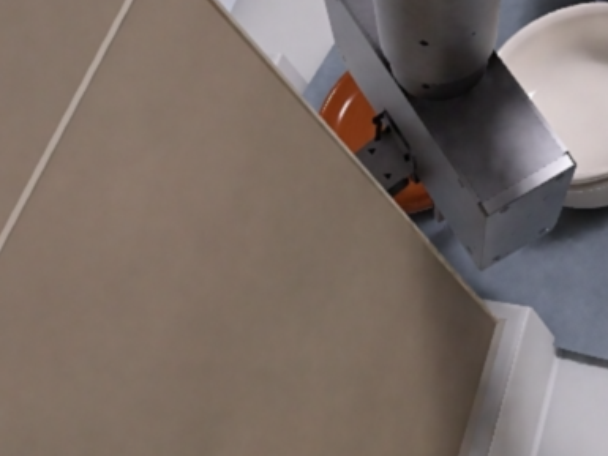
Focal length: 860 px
Operator: whats closer to the camera the surface at (x=532, y=43) or the surface at (x=378, y=93)
[A] the surface at (x=532, y=43)
[B] the surface at (x=378, y=93)
Robot: B
Operator: What is the distance between the surface at (x=378, y=93) and the surface at (x=539, y=30), measured point to point?
[A] 46.0 cm
[B] 25.7 cm
[C] 8.0 cm
[D] 14.3 cm
Robot: D
Operator: Seen from the camera, which is farther off, the surface at (x=476, y=253) or the surface at (x=544, y=254)?
[A] the surface at (x=476, y=253)
[B] the surface at (x=544, y=254)
Robot: B
Operator: For the surface at (x=577, y=0) and the surface at (x=394, y=19), which is farther from the camera?
[A] the surface at (x=577, y=0)
[B] the surface at (x=394, y=19)
Robot: A
